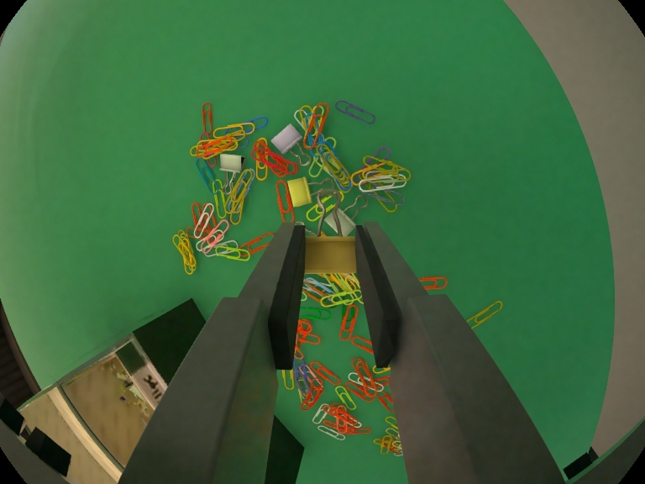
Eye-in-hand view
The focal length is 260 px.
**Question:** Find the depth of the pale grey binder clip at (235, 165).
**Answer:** The camera is 16.4cm from the pale grey binder clip at (235, 165).

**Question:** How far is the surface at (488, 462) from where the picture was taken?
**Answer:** It's about 1.3cm away.

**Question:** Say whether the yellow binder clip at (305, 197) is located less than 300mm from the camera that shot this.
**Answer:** Yes.

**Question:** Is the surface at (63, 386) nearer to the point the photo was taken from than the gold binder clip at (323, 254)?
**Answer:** No.

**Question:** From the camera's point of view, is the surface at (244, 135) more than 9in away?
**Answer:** No.

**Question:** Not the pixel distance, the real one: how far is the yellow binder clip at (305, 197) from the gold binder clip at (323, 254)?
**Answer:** Roughly 8.6cm.

